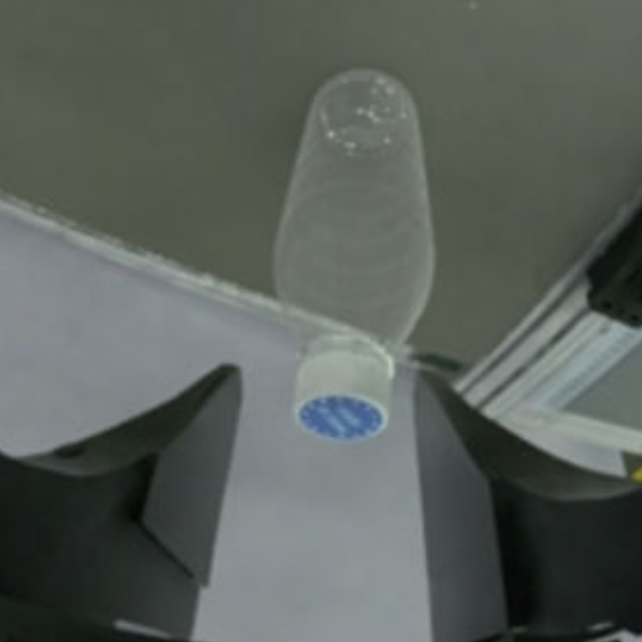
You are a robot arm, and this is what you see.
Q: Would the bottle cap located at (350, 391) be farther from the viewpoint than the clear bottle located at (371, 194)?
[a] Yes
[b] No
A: b
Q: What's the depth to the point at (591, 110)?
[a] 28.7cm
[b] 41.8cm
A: a
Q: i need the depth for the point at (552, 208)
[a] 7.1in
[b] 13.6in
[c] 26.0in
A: b
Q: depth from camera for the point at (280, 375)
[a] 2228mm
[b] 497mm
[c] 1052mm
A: b
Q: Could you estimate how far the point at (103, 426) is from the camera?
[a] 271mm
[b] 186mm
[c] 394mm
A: c
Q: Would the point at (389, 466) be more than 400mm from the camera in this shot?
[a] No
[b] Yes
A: b
